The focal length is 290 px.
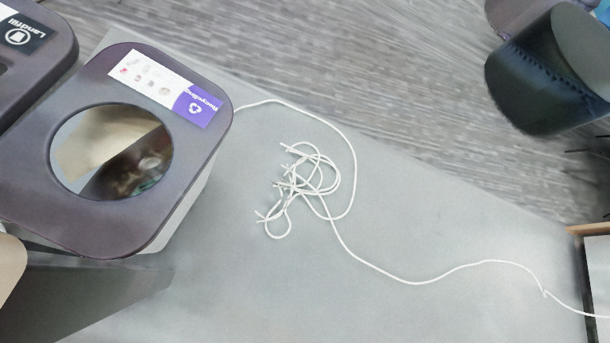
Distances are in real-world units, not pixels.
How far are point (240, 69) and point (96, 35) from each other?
55.4 centimetres

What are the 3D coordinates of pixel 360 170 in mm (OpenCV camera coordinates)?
(261, -6, 1336)

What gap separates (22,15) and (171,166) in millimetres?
387

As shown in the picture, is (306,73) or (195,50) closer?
(195,50)

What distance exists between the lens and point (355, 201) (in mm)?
1275

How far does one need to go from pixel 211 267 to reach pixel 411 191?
3.150 feet

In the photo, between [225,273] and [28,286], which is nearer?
[28,286]

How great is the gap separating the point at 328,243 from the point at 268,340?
0.41 metres

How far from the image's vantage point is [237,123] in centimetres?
120.0

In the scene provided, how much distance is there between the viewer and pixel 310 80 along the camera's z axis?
4.591 feet

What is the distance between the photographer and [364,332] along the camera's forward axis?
1.11 m

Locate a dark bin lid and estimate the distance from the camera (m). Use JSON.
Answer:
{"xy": [150, 209], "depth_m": 0.505}

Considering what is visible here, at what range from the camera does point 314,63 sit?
1442 millimetres

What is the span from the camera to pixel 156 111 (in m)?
0.56

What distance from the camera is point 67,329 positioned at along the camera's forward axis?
20.2 cm

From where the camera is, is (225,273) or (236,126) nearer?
(225,273)

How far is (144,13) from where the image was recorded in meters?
1.21

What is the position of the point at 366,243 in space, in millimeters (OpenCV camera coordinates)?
(264, 309, 1229)
